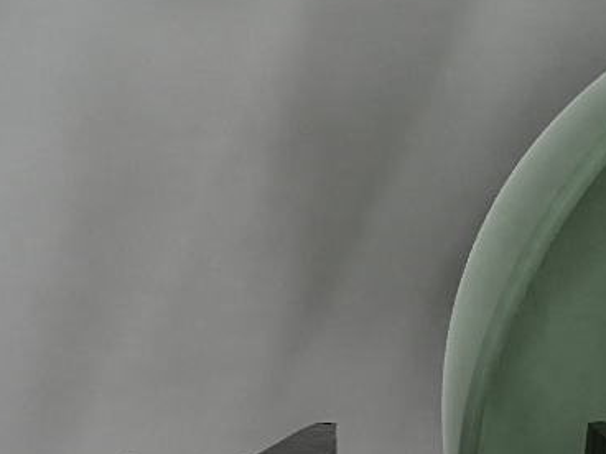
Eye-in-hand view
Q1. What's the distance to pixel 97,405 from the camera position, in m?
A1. 0.171 meters

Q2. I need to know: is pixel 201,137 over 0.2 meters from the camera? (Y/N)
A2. N

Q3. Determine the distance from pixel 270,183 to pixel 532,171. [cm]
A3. 5.2 centimeters

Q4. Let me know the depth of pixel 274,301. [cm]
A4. 17.3 centimeters

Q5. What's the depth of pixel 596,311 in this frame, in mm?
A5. 179 millimeters

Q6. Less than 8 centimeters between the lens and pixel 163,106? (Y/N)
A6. N

